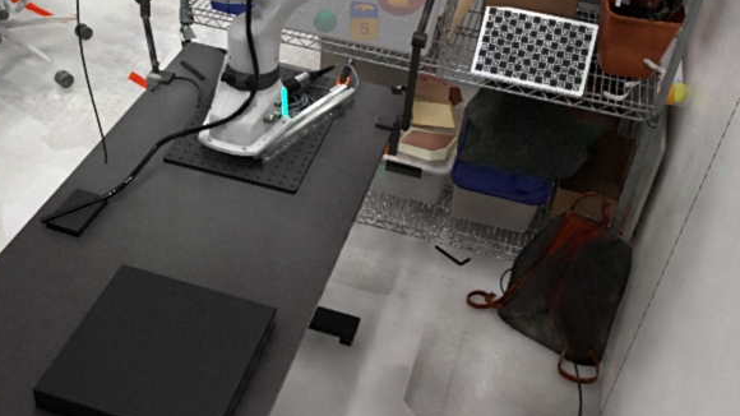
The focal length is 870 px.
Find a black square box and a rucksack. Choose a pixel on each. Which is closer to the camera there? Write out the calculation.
Black square box: at (162, 332), depth ≈ 145.7 cm
Rucksack: at (560, 260), depth ≈ 246.3 cm
Depths: 145.7 < 246.3
Closer to the camera: black square box
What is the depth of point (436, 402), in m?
2.373
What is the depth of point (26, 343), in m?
1.479
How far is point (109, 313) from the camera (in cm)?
148.0
